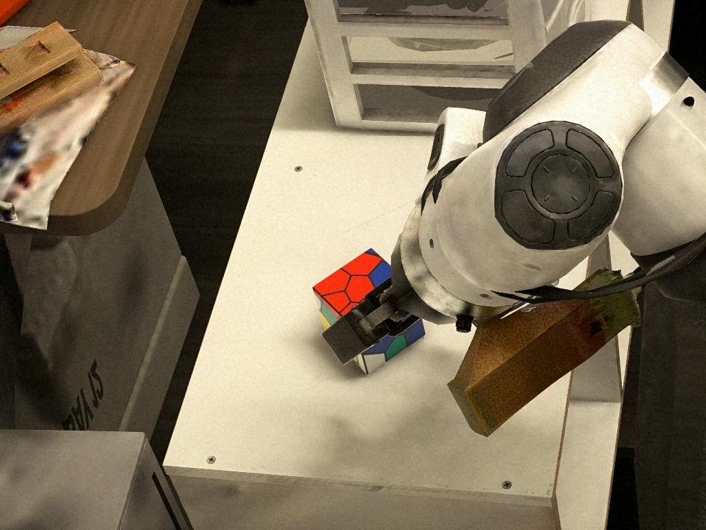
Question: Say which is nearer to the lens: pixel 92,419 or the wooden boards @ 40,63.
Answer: the wooden boards @ 40,63

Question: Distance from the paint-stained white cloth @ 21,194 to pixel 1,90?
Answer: 0.12 m

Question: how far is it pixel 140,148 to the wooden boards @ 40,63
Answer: 0.13 m

